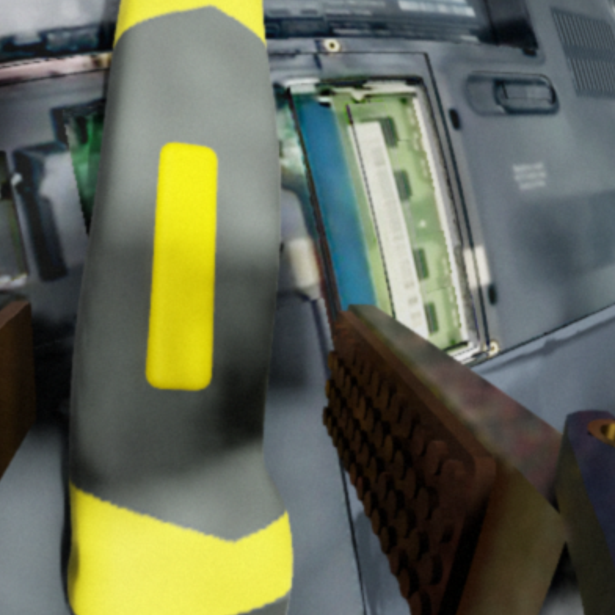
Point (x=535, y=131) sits 17 cm from the camera.
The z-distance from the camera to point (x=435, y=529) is 5 cm.
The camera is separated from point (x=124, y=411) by 9 cm.
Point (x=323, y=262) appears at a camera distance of 13 cm.
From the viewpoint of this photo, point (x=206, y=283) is 10 cm away.
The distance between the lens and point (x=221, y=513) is 10 cm.
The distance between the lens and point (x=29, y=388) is 9 cm.
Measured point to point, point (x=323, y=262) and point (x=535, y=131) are 9 cm apart.
